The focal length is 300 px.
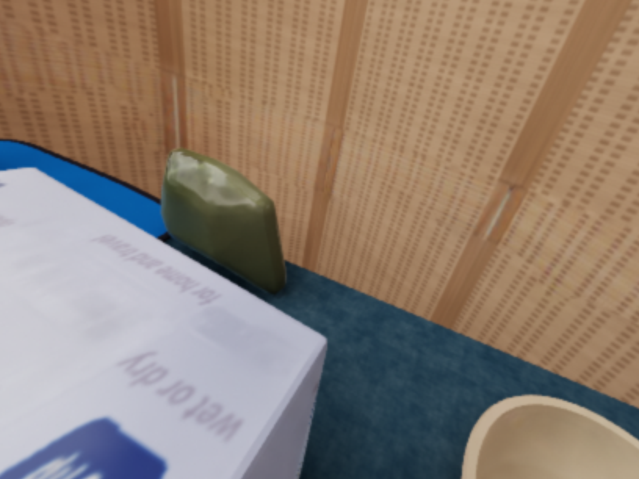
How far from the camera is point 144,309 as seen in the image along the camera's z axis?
11.2cm

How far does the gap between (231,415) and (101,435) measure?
0.03 meters

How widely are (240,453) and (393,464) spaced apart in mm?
137

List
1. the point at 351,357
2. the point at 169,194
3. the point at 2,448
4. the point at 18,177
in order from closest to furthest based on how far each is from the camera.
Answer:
the point at 2,448, the point at 18,177, the point at 351,357, the point at 169,194

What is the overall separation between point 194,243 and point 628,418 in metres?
0.37

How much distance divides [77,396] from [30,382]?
13mm

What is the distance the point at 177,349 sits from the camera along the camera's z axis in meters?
0.10

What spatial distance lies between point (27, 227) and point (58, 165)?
1.074 ft

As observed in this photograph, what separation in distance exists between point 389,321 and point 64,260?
21.6 centimetres

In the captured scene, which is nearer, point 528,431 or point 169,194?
point 528,431

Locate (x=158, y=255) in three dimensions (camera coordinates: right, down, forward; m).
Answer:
(-0.063, 0.006, 0.136)

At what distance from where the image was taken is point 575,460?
14.9 cm

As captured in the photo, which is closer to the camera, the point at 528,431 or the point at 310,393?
the point at 310,393

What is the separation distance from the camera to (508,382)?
223 millimetres

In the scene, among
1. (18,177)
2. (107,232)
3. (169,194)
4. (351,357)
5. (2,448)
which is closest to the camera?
(2,448)

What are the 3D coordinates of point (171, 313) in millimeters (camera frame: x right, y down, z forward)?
(-47, 25, 111)

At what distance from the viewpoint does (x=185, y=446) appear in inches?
3.09

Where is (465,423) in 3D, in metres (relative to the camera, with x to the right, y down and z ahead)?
(0.101, 0.123, 0.195)

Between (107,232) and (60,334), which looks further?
(107,232)

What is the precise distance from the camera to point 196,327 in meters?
0.11

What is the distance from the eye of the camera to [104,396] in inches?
3.42

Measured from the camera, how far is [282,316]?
0.378 ft

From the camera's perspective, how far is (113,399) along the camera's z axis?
0.09 m
